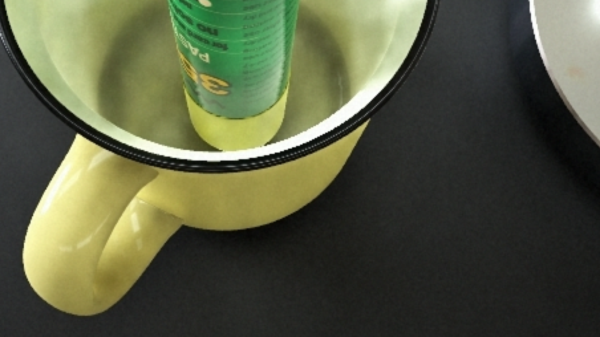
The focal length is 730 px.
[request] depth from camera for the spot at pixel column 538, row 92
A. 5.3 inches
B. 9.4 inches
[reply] B
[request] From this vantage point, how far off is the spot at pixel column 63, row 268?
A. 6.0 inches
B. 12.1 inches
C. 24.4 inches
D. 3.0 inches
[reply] A
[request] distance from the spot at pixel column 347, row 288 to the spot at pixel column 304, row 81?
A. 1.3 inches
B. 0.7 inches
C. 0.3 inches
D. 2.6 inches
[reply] D
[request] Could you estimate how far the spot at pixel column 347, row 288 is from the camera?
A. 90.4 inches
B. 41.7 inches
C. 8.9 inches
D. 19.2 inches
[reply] C
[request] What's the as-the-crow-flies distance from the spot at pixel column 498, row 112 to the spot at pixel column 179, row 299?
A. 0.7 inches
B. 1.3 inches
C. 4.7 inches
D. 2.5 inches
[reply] C
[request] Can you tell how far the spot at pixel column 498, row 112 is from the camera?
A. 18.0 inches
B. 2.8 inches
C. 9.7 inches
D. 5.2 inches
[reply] C
